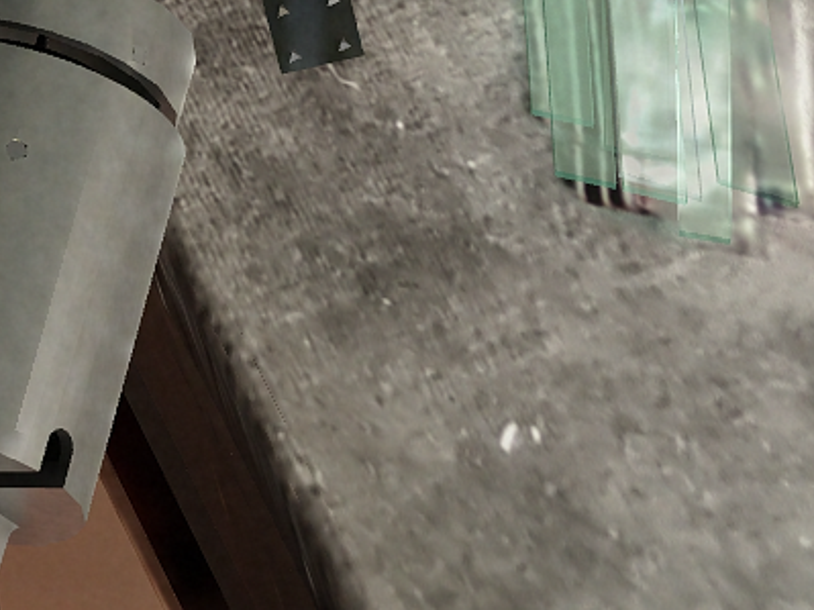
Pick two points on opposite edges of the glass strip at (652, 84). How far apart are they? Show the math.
Real span ≈ 3.0 cm
Endpoints: (612, 88), (691, 81)
Span in the image = sqrt((691 - 612)^2 + (88 - 81)^2) = 79 px
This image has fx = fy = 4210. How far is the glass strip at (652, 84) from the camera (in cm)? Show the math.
Distance from the camera = focal length * real span / span in the image = 4210 * 3.0 / 79 = 159.9 cm
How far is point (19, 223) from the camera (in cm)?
103.0
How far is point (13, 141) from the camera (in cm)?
103.7
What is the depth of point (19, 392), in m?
1.019
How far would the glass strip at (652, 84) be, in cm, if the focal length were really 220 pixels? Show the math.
Distance from the camera = focal length * real span / span in the image = 220 * 3.0 / 79 = 8.4 cm
